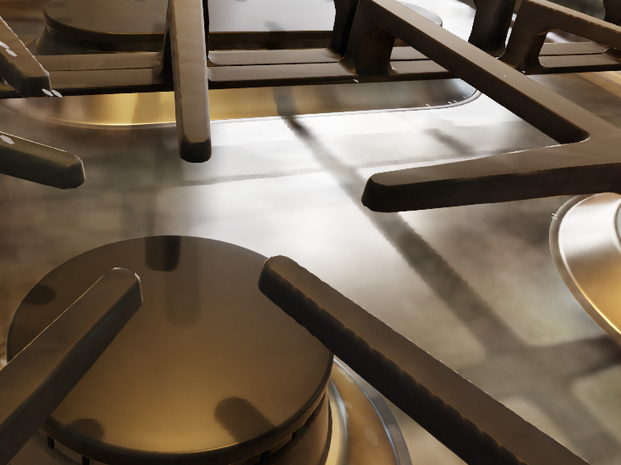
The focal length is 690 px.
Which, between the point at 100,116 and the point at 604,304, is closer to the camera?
the point at 604,304

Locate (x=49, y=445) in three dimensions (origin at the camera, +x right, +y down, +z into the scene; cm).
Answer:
(-4.8, 3.9, 12.7)

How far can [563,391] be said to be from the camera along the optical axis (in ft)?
0.678

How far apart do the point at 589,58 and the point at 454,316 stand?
17.6 cm

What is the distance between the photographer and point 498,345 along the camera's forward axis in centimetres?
22.0

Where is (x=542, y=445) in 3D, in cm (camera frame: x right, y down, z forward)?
(2.9, 2.7, 9.0)

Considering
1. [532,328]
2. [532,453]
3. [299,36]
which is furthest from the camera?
[299,36]

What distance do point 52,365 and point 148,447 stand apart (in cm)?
3.6

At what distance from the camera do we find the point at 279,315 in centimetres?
15.2

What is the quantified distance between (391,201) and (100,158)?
0.571ft

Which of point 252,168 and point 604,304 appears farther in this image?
point 252,168

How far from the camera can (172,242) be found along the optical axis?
0.168 m

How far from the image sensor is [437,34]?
235 mm

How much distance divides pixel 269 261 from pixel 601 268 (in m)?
0.179

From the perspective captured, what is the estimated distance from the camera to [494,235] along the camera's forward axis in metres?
0.275

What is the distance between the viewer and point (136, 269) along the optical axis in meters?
0.158

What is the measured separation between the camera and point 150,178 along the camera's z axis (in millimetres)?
273

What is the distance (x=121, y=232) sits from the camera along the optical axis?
0.789ft

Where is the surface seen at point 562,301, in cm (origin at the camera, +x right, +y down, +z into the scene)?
(8.7, 2.4, 24.4)

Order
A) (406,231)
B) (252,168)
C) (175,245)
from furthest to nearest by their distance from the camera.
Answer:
(252,168)
(406,231)
(175,245)

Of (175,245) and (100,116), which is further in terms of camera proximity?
(100,116)

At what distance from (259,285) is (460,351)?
117 millimetres
